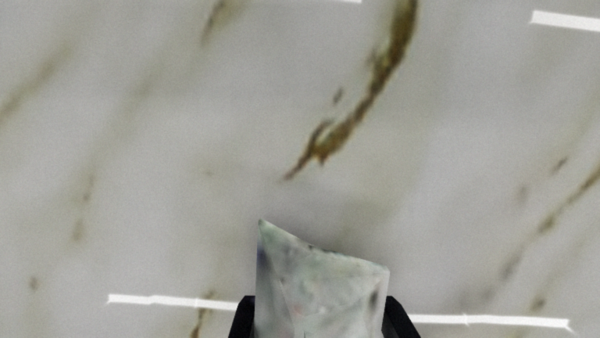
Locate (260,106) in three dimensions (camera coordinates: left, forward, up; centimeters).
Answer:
(2.0, 9.4, 3.2)

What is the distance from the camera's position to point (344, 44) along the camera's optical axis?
0.090 meters

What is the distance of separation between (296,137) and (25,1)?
0.463 feet

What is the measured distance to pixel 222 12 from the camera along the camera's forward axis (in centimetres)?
8.7

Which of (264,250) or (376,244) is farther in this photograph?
(376,244)

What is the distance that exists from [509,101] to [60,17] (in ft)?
0.742

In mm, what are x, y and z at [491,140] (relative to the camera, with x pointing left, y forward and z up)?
(-103, 98, 15)

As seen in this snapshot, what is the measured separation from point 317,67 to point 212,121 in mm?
60

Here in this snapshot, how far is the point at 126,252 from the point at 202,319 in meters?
0.061

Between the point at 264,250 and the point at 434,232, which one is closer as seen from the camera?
the point at 264,250

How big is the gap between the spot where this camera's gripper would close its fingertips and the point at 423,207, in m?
0.082

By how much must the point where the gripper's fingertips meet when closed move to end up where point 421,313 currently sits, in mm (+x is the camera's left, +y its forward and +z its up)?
(-69, 21, -17)

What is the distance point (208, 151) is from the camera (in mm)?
98

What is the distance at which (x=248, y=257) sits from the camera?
108 millimetres

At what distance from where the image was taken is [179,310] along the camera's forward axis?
0.113 metres

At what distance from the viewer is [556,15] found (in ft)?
0.291

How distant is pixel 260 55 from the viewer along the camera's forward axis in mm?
90

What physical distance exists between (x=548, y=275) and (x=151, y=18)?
0.265m

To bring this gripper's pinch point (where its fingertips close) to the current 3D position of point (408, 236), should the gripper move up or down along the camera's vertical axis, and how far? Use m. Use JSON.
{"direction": "up", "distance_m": 0.035}

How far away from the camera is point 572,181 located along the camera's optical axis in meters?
0.103

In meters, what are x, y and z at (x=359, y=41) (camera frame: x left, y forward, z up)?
(-0.029, 0.089, 0.063)

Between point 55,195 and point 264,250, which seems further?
point 55,195

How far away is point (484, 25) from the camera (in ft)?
0.292

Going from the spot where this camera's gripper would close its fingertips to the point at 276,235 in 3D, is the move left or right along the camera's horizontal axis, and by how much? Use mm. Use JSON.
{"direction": "left", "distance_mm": 18}

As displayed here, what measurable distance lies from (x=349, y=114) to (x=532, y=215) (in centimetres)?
12.3
